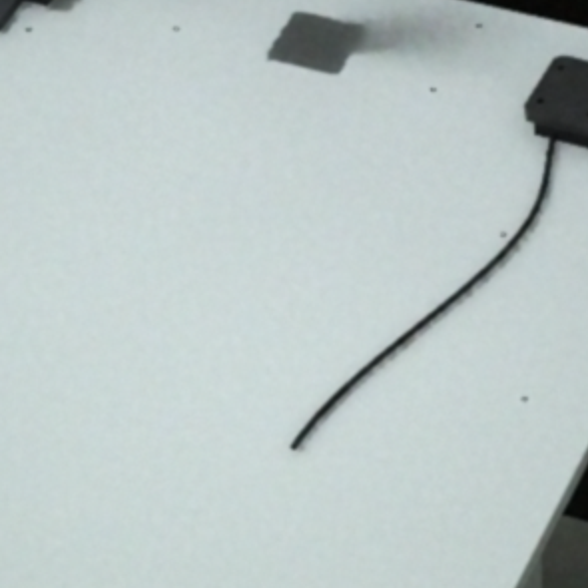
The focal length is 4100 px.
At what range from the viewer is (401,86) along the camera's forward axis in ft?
10.022

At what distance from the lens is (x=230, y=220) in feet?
9.708

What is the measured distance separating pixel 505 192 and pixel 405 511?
0.323 metres

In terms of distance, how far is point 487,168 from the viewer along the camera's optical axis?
117.46 inches

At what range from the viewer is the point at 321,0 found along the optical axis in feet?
10.277

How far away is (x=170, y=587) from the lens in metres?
2.703

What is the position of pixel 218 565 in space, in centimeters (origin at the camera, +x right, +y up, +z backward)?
(-5.0, -18.0, -271.5)

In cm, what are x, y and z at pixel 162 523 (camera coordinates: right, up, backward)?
(-8.8, -15.3, -274.5)

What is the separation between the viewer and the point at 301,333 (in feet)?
9.414

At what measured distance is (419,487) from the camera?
9.040ft

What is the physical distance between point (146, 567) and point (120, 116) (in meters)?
0.456

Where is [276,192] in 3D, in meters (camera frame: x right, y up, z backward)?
(-0.013, 0.074, -2.978)

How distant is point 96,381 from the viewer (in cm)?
284.7

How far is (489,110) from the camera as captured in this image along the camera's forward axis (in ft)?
9.939
